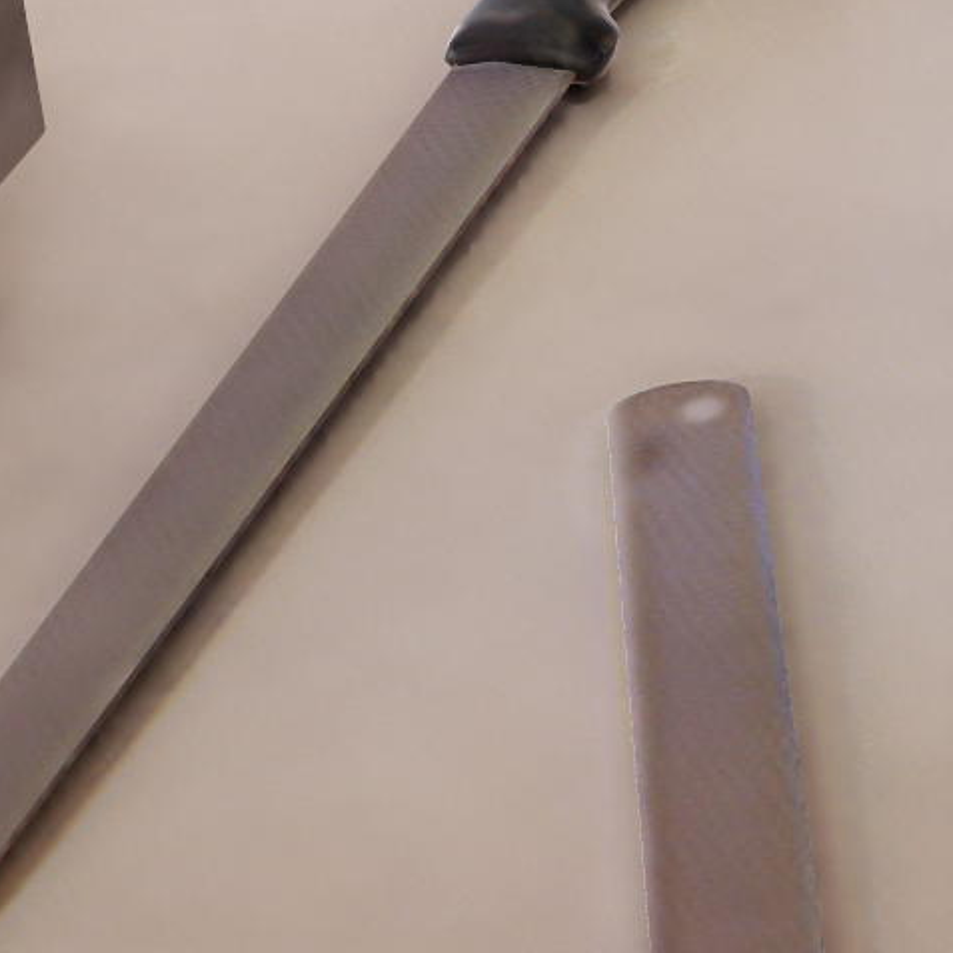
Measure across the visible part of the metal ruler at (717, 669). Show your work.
Physical size ≈ 2.2 cm
Edges: (627, 677), (784, 664)
Size in the image = √((784 − 627)² + (677 − 664)²) = 158 px
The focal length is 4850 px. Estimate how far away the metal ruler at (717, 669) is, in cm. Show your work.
Distance from the camera = focal length × physical size ÷ size in the image = 4850 × 2.2 ÷ 158 = 67.5 cm
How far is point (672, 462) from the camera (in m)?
0.734
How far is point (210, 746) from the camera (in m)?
0.697
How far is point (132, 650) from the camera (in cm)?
71.4
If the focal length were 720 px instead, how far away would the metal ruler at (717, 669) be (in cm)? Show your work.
Distance from the camera = focal length × physical size ÷ size in the image = 720 × 2.2 ÷ 158 = 10.0 cm
